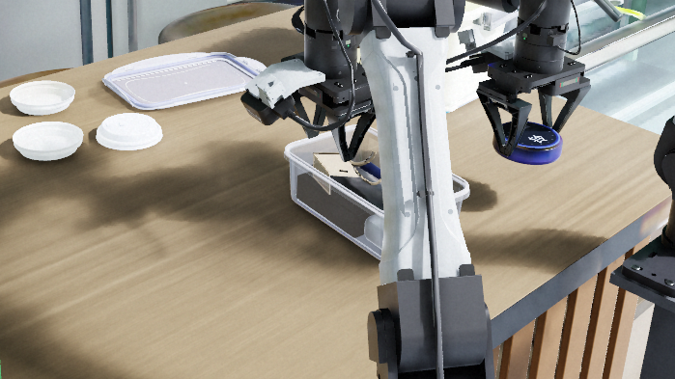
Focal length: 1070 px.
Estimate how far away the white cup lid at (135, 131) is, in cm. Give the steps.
Real size: about 7.9 cm
Endpoints: (96, 131), (161, 131)
Size in pixels = 161 - 96 = 65 px
Depth = focal length * real size / size in pixels = 1070 * 7.9 / 65 = 130.0 cm
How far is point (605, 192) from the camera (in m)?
1.321
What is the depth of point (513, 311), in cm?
108.5
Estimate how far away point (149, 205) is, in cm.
120.3
